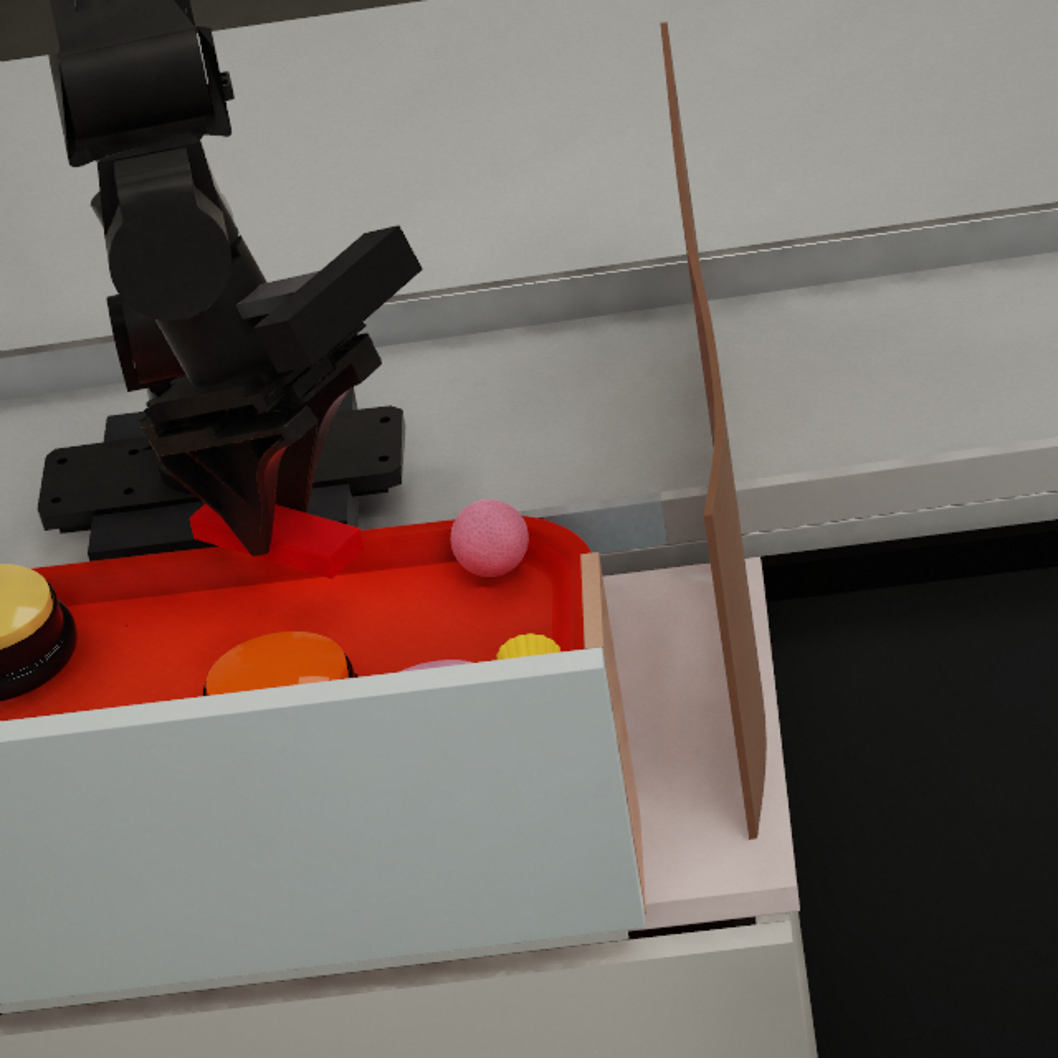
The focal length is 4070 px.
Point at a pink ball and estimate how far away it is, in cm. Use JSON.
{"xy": [496, 549], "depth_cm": 208.1}
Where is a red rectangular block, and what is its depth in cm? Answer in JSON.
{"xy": [291, 544], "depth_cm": 204.4}
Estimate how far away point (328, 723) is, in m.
1.813
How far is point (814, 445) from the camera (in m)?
2.215
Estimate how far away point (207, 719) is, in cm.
181.1
